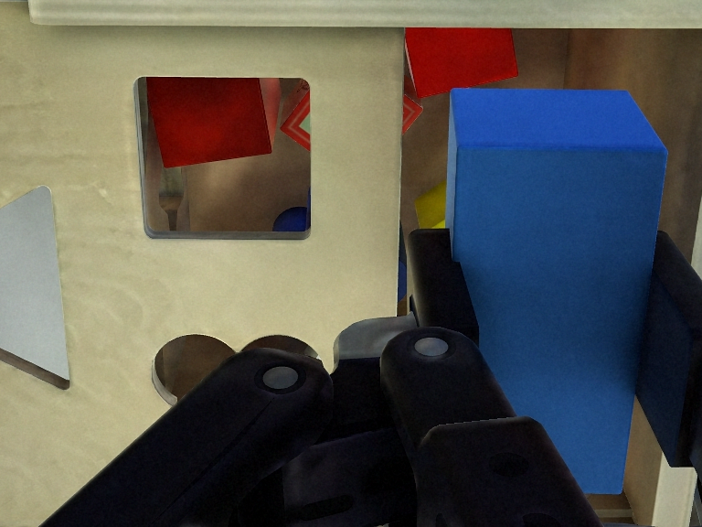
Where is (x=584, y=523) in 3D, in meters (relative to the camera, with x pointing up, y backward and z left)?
(-0.022, -0.087, -0.020)

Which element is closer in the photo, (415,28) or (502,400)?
(502,400)

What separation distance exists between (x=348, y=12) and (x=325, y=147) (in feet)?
0.102

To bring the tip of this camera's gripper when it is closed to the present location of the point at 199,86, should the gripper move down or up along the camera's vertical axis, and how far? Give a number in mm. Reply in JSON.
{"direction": "up", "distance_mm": 47}

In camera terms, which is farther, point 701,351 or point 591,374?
point 591,374

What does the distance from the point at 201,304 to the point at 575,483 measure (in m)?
0.139

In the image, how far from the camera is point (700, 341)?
133 millimetres

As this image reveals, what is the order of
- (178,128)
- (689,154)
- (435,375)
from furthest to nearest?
(178,128)
(689,154)
(435,375)

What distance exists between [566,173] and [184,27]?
0.088m

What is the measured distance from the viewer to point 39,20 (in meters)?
0.186

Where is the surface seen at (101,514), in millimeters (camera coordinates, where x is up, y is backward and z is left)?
(-23, -95, 23)

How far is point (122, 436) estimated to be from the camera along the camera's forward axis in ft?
0.771

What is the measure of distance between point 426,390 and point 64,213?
0.400 feet

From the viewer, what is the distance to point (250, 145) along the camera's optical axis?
0.266 metres

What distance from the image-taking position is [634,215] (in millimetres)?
146

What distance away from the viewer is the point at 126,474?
0.328 ft

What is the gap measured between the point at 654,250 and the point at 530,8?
56mm

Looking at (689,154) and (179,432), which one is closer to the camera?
(179,432)

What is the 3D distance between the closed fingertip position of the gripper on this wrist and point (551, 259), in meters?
0.020

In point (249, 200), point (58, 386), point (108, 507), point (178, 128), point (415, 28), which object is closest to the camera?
point (108, 507)

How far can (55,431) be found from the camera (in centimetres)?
23.4

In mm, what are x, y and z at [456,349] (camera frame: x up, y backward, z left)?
(-10, -122, -13)

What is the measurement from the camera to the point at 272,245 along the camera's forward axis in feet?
0.709

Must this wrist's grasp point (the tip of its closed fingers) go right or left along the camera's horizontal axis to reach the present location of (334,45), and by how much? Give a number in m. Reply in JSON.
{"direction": "left", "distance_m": 0.033}

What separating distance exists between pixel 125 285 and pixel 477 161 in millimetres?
102

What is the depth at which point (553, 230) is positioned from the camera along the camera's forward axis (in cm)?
14.8

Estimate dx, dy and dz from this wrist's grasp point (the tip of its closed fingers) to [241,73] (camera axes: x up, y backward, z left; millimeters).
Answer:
(40, -31, 52)
